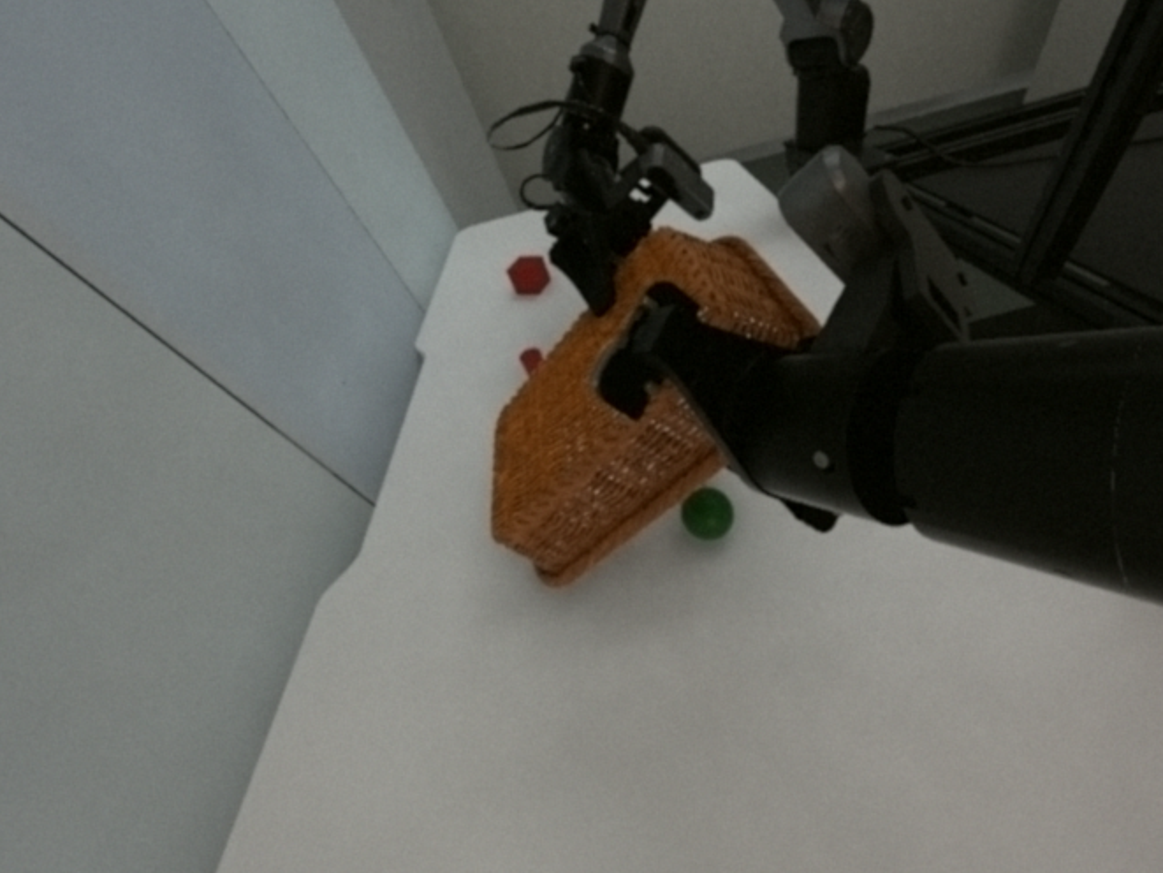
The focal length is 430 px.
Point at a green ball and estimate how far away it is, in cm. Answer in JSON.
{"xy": [708, 511], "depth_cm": 33.9}
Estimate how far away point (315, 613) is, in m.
0.393
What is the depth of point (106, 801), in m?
0.245
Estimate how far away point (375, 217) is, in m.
0.693
